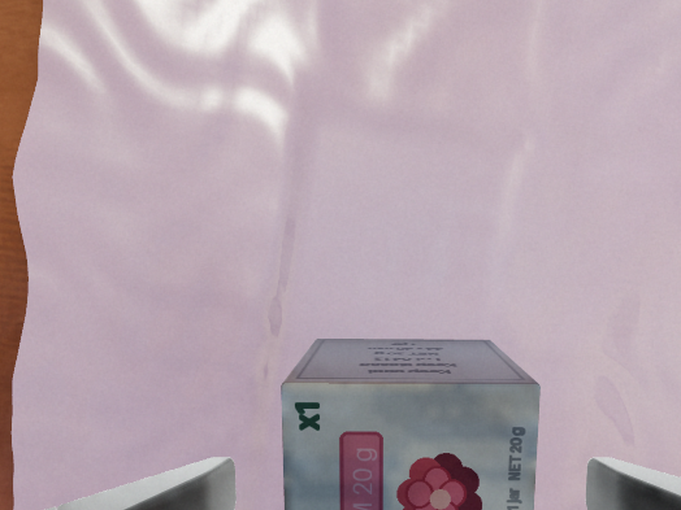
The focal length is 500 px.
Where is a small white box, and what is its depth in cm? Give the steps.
Position in the image: (398, 423)
Edge pixels: (283, 472), (535, 472)
Size in the image = 535 - 283 = 252 px
Real size: about 4.4 cm
Depth = focal length * real size / size in the image = 500 * 4.4 / 252 = 8.7 cm
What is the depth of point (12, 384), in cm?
13.1
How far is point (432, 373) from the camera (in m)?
0.092
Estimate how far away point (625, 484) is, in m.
0.082
